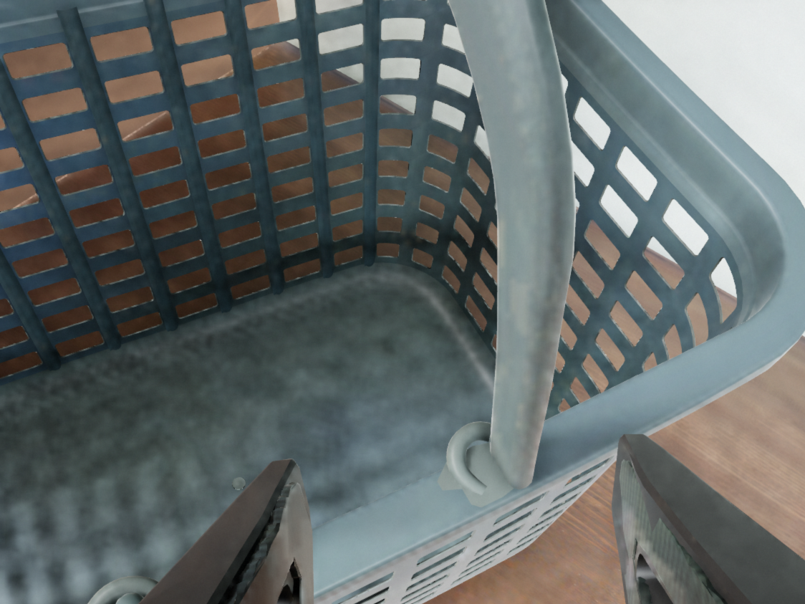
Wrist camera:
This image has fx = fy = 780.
Is the target, the grey plastic basket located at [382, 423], left or right of where the fingers are?
Answer: left
How far must the fingertips go to be at point [601, 549], in metres? A rough figure will do.
Answer: 0.42
Approach-axis distance from fingertips to point [446, 390], please. Answer in metres. A rough figure will do.
Answer: 0.34
Distance of point [531, 375] from the gripper fingertips, in metres? A rough figure will do.
Answer: 0.06
